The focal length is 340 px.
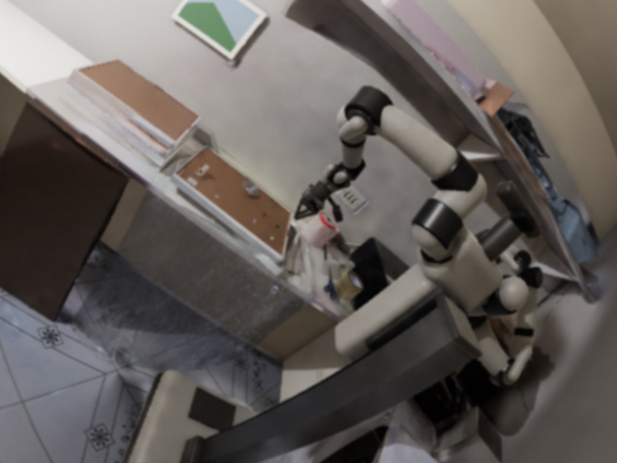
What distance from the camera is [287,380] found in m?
1.87

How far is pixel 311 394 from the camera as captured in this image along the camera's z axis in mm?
805

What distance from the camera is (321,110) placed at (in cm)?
128.0

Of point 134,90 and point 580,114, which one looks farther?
point 580,114

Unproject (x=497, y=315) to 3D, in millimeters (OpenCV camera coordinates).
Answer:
(465, 208, 744)

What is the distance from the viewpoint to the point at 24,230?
0.92 m

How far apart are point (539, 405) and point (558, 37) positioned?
61.13 inches

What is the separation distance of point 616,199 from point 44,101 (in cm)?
277.7

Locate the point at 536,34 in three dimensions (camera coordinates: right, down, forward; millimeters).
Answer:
(1029, -805, 1100)

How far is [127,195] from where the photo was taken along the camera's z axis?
1471 millimetres

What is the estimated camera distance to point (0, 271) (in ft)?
3.17

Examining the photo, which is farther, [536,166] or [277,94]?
[277,94]

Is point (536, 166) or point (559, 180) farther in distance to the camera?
point (559, 180)

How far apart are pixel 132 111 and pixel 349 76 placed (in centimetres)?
79.5

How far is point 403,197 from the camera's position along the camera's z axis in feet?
4.84

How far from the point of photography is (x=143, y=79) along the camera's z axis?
109.6 cm

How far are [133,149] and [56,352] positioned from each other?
0.89 m
